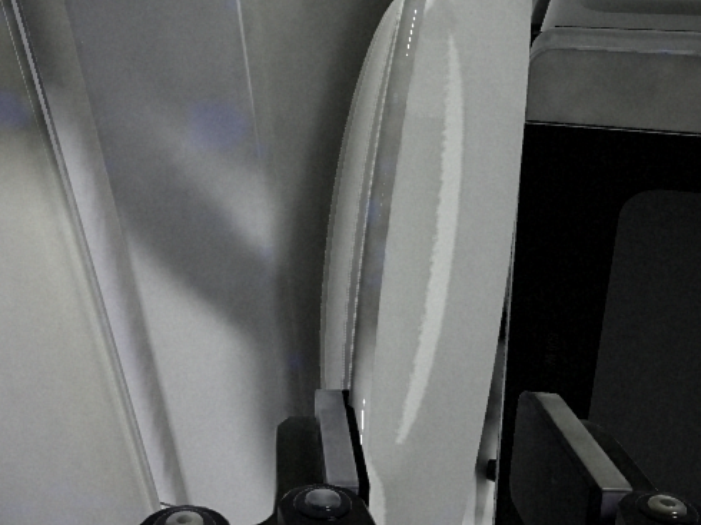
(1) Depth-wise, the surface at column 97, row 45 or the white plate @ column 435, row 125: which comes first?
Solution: the surface at column 97, row 45
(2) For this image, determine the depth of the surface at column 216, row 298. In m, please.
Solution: roughly 0.183 metres
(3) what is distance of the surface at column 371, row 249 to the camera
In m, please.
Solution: roughly 0.147 metres
